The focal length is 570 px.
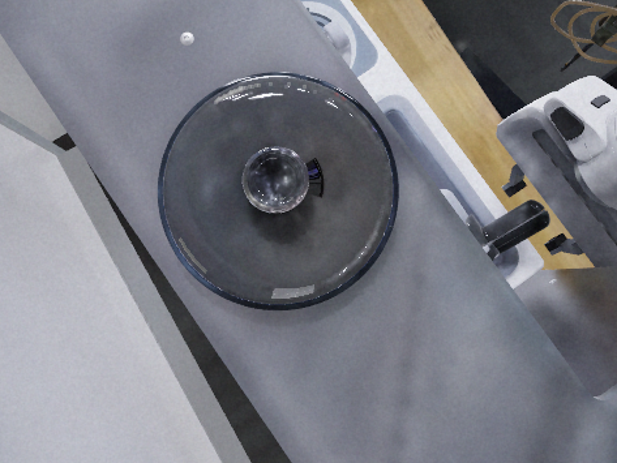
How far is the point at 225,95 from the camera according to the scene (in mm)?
282

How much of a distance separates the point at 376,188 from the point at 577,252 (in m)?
0.400

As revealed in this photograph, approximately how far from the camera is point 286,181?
260mm

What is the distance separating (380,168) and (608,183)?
30.5cm

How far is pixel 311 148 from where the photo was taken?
27.5cm

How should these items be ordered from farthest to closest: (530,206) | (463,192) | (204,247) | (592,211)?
(463,192), (530,206), (592,211), (204,247)

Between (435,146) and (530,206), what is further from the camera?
(435,146)

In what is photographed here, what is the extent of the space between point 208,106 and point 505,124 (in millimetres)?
387

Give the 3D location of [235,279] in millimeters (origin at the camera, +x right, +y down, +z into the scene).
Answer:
(-35, 23, 272)

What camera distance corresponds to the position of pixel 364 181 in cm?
27.5

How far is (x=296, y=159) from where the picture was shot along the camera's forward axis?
0.260 metres

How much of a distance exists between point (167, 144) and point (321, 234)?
0.092 metres

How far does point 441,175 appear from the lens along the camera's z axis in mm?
680

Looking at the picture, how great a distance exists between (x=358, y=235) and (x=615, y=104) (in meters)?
0.360

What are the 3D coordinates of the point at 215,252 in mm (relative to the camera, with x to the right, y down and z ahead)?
(-45, 10, 272)

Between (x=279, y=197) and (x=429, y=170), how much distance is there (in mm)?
473

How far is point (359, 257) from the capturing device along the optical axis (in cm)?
27.6

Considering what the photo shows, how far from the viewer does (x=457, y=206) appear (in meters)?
0.638

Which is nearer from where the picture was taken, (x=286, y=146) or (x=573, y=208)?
(x=286, y=146)

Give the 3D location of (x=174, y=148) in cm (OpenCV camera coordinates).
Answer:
(-6.7, -4.2, 28.2)

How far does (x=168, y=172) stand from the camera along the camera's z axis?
0.279m

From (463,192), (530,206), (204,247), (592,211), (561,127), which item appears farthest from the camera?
(463,192)

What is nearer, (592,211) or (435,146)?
(592,211)
